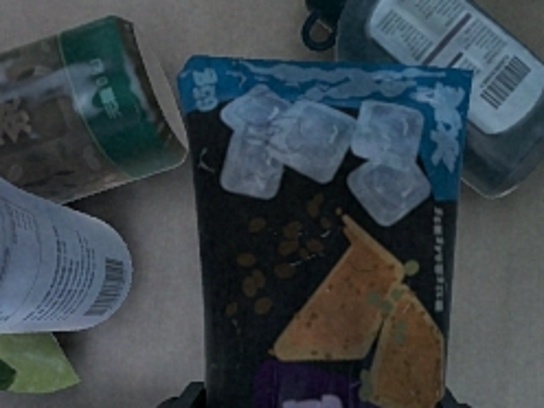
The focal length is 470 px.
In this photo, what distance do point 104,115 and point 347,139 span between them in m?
0.108

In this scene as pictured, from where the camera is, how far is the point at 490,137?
208 mm

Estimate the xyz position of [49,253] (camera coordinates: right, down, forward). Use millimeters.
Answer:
(-75, 19, 173)

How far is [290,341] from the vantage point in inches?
4.77

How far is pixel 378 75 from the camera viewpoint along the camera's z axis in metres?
0.163

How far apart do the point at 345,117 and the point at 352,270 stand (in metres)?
0.051

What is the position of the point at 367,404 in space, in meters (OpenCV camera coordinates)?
(0.025, 0.052, 0.113)

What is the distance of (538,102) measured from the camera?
0.686 feet

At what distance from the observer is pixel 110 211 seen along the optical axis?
25.9cm

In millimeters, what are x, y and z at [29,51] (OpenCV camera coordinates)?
(-94, -58, 214)

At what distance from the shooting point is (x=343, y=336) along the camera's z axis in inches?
4.64

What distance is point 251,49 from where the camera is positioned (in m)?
0.272

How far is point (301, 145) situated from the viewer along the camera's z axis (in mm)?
144

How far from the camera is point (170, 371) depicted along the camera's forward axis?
0.774 ft
